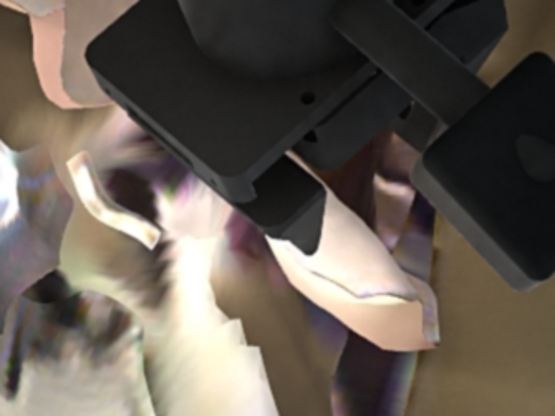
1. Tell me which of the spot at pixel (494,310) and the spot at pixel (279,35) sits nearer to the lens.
I'd say the spot at pixel (279,35).
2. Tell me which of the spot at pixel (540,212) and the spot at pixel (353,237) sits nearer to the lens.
I'd say the spot at pixel (540,212).
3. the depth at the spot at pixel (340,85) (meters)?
It's about 0.442 meters away.
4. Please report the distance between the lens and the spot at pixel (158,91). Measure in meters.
Somewhere near 0.453 meters.
